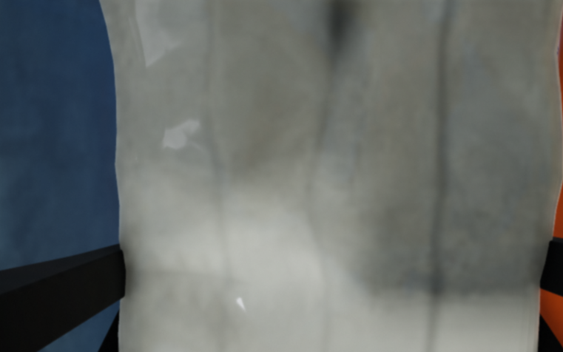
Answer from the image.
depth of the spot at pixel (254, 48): 7.6 centimeters
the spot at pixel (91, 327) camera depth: 14.5 centimeters
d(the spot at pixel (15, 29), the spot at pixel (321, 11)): 8.2 centimeters
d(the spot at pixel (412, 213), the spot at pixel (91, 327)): 11.8 centimeters
